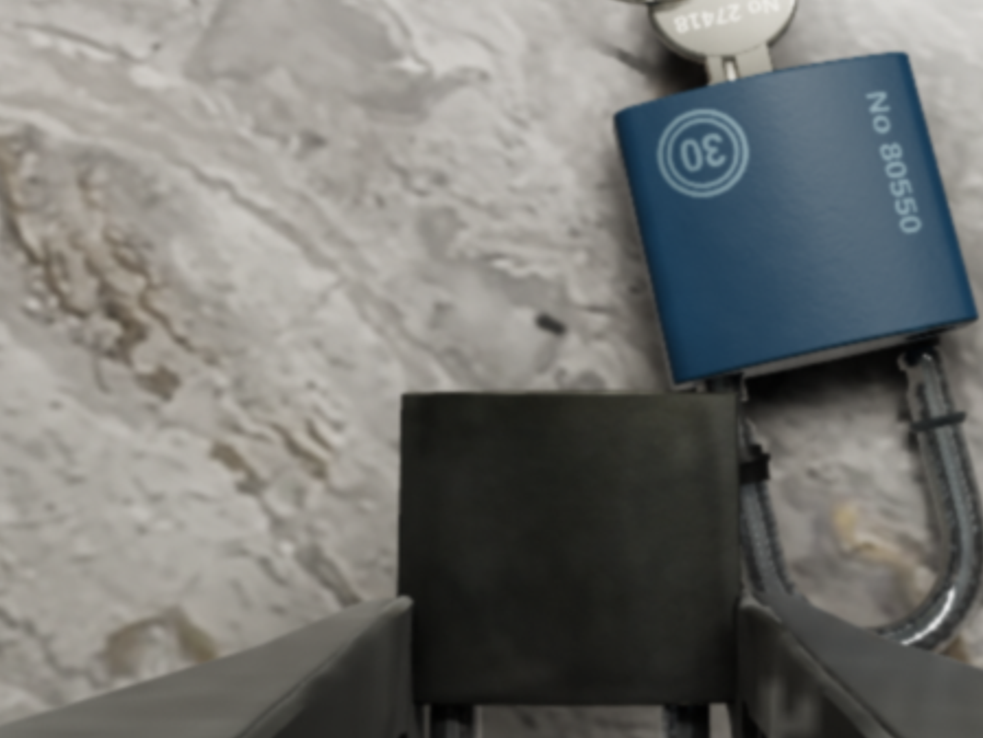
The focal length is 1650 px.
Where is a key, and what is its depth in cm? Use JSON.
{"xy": [745, 22], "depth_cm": 20.7}
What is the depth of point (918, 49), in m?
0.216
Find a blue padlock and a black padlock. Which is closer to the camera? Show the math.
Blue padlock: at (804, 163), depth ≈ 19.6 cm
Black padlock: at (620, 601), depth ≈ 15.1 cm
Depths: 15.1 < 19.6
Answer: black padlock
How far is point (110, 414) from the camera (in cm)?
20.3
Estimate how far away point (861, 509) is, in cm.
20.2
